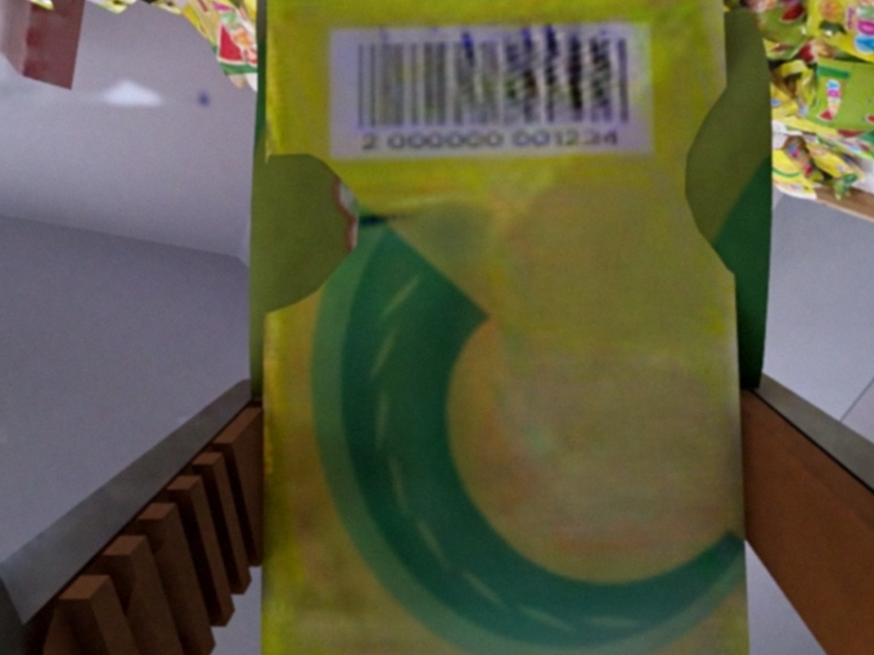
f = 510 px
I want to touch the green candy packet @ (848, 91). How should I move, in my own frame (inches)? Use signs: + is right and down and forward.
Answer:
[+8.2, -2.9, +10.6]
